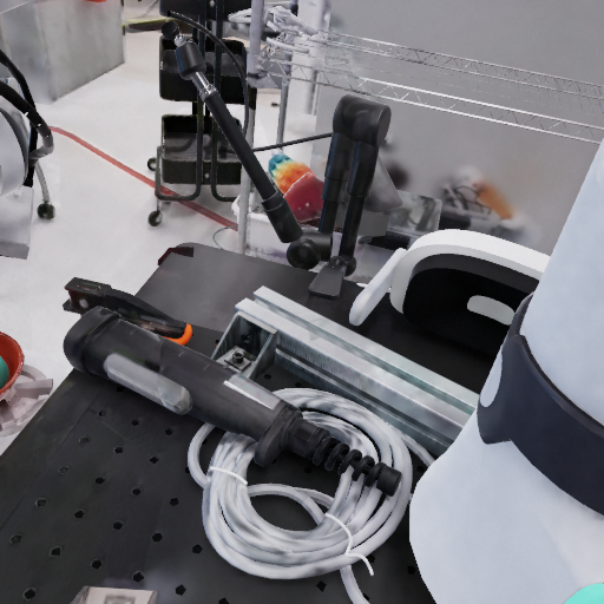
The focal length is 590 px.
> The point at x=424, y=345 is how far from the camera? A rough figure will do.
54 cm
> how far apart the white headset @ x=452, y=284 and the point at x=185, y=122
A rough figure will do.
199 cm
> What depth does the camera see the point at x=20, y=486 at? A rough figure will do.
38 cm
> How far is it from the point at x=56, y=565 over to the point at x=424, y=345? A rough figure will do.
34 cm
> What's the distance to the point at x=477, y=425 from the camera position? A rough figure will do.
28 cm
